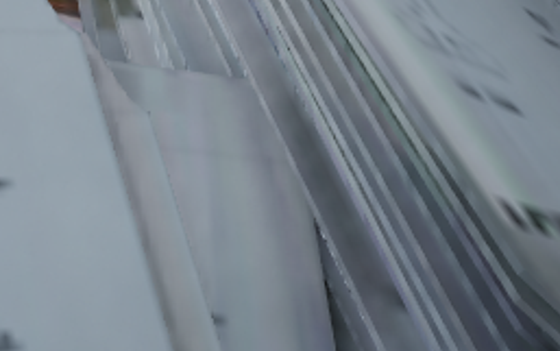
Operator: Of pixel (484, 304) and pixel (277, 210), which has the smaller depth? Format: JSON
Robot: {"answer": "pixel (484, 304)"}
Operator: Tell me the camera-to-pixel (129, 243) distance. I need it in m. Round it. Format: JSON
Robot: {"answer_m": 0.17}
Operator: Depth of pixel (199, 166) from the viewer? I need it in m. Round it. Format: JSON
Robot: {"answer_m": 0.20}
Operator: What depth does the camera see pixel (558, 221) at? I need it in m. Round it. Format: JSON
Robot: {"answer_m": 0.17}
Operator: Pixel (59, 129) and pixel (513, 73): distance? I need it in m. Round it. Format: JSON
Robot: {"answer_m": 0.09}
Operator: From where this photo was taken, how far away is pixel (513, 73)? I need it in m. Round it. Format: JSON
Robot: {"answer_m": 0.21}
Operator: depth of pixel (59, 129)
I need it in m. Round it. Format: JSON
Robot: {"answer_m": 0.19}
